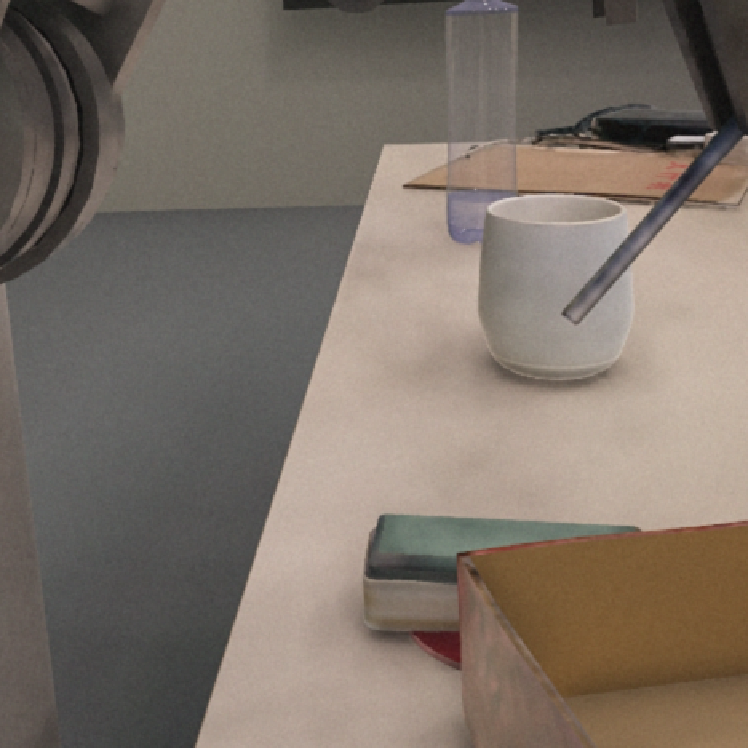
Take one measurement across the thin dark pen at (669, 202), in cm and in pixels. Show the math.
True span ≈ 10.3 cm
Edges: (566, 321), (738, 125)
Span in pixels = √((738 - 566)² + (321 - 125)²) = 261 px
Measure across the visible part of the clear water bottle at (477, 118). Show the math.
True span ≈ 6.0 cm
Edges: (447, 118), (516, 118)
Span in pixels = 516 - 447 = 69 px
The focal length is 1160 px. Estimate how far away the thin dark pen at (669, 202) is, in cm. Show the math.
Depth = focal length × true span / span in pixels = 1160 × 10.3 / 261 = 45.8 cm
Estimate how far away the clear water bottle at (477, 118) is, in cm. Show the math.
Depth = focal length × true span / span in pixels = 1160 × 6.0 / 69 = 100.9 cm
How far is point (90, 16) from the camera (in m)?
0.33
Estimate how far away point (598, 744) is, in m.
0.39
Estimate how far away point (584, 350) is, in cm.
70.3
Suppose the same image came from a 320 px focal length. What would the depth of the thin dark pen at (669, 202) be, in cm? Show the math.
Depth = focal length × true span / span in pixels = 320 × 10.3 / 261 = 12.6 cm
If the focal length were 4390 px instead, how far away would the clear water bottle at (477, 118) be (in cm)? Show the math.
Depth = focal length × true span / span in pixels = 4390 × 6.0 / 69 = 381.7 cm
